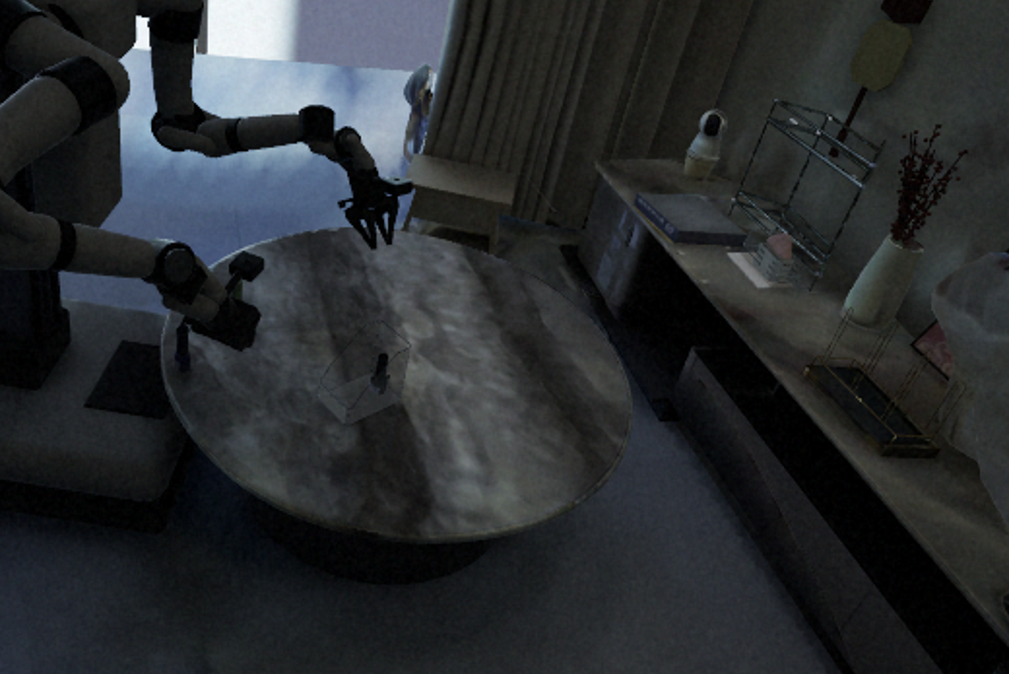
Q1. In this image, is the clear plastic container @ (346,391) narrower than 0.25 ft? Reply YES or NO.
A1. NO

